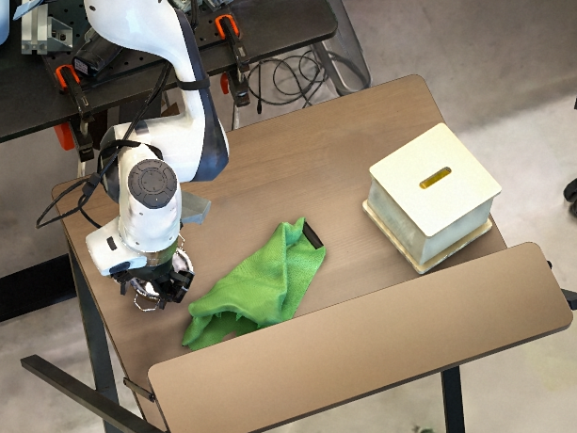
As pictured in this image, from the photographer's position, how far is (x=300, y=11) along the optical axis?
4622 mm

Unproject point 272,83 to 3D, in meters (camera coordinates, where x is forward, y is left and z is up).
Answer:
(5.437, 0.030, 0.249)

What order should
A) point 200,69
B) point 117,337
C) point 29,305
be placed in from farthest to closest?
point 29,305 → point 117,337 → point 200,69

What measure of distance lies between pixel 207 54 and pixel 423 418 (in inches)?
35.48

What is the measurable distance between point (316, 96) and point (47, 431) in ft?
2.774

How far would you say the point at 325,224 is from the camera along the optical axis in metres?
4.500

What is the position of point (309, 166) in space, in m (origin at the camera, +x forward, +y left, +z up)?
(4.549, -0.032, 0.079)

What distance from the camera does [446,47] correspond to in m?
5.503

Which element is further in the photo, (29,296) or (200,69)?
(29,296)

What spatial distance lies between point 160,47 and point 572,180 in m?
1.502

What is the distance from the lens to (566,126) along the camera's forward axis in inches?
214.04

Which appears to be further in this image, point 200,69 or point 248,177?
point 248,177

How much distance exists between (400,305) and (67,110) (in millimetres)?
621

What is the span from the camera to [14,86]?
4515mm

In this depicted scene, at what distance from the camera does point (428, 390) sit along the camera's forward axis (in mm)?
5151

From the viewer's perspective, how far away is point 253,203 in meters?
4.508

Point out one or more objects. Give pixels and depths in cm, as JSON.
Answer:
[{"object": "green cloth", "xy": [296, 252], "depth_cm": 446.7}]

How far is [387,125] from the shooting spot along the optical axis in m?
4.596
